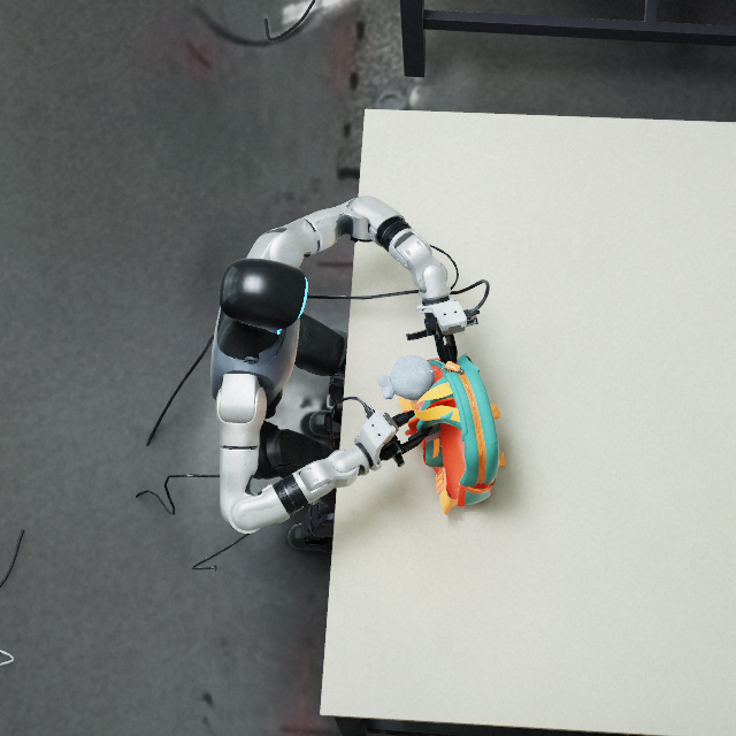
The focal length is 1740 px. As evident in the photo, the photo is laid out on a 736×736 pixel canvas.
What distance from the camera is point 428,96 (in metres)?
4.307

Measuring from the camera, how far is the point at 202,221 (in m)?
4.224

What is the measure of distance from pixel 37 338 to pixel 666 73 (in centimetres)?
167.0

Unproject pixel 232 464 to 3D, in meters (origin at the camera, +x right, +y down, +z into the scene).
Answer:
(-0.230, 0.163, 2.957)

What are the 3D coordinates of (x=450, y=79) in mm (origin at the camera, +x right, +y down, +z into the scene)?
(204, -716, 4318)

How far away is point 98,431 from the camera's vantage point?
4.062 meters

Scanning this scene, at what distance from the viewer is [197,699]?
12.631ft

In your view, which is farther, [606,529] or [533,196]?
[533,196]

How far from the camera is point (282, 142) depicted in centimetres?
428.4

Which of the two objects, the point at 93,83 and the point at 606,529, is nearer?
the point at 606,529

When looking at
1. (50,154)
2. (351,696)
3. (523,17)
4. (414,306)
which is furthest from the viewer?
(50,154)

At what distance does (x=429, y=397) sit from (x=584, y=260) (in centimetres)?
51.9

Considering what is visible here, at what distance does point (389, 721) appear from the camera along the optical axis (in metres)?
3.481

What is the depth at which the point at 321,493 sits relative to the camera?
2990mm

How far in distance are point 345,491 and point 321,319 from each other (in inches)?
39.42

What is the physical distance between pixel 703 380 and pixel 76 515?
1539 millimetres

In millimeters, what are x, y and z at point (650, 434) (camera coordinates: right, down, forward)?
(520, 122, 3199)

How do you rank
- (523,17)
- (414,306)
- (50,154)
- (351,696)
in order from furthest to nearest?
(50,154), (523,17), (414,306), (351,696)

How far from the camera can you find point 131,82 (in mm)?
4357

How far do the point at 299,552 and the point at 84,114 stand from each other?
1249mm

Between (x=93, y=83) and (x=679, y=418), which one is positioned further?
(x=93, y=83)

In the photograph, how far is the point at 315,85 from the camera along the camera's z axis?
4330 millimetres

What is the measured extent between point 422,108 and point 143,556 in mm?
1294
